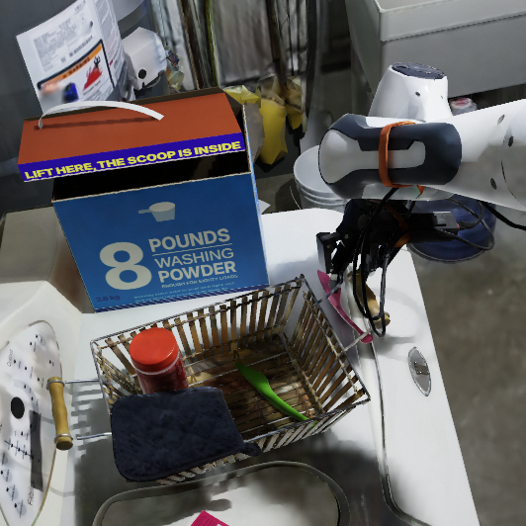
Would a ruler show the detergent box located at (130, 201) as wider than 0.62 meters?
no

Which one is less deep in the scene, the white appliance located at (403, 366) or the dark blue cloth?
the dark blue cloth

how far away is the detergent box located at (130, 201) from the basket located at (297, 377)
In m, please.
0.35 meters

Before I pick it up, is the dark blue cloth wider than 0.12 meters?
yes

